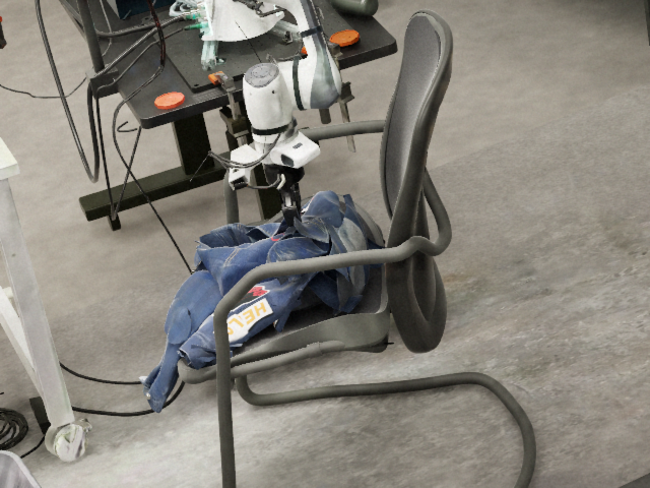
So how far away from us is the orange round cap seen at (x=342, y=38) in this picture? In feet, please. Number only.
15.7
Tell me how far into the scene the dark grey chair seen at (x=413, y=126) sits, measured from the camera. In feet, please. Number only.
13.9
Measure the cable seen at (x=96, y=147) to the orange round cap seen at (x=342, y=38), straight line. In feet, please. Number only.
2.0
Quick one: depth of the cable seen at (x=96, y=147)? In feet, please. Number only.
16.2
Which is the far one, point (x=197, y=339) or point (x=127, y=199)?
point (x=127, y=199)
